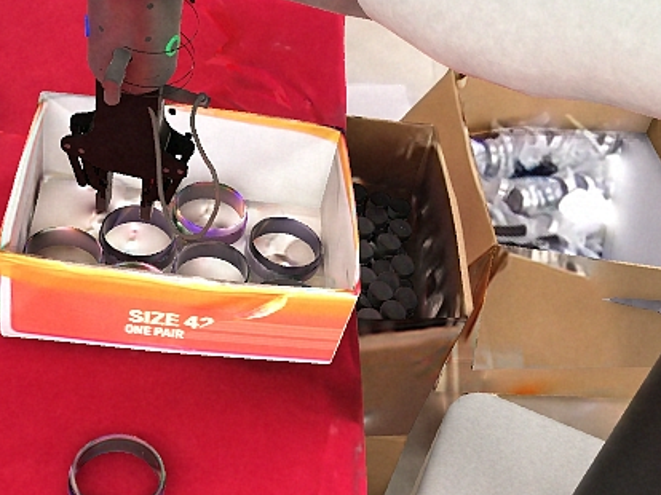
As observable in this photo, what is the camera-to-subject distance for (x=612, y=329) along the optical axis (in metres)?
1.756

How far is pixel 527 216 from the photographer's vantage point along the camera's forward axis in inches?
71.87

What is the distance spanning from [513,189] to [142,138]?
1264mm

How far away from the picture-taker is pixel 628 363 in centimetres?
180.9

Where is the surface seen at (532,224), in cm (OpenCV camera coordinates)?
(33.4, -3.8, 180.3)

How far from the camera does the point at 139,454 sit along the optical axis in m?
0.845

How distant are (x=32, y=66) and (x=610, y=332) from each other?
1028mm

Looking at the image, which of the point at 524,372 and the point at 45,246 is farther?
the point at 524,372

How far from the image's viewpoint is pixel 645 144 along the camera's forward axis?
2.096 meters

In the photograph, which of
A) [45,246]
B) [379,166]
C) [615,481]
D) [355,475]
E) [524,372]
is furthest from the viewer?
[524,372]

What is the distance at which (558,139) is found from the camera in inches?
80.67

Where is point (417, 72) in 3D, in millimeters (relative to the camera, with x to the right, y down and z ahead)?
(205, -412, 2559)

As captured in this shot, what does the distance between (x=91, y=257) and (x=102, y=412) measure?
6.74 inches

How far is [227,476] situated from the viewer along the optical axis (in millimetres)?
854

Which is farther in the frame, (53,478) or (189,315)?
(189,315)

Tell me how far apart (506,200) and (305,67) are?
699mm

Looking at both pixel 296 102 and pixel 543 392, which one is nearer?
pixel 296 102

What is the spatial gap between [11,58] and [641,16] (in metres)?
0.925

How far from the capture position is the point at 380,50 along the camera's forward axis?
2597mm

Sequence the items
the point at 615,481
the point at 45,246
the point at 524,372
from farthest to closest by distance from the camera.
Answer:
the point at 524,372
the point at 615,481
the point at 45,246

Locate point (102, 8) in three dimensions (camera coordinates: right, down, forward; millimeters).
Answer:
(-132, -139, 625)

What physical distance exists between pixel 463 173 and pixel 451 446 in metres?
0.496

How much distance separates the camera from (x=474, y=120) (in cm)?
203.5
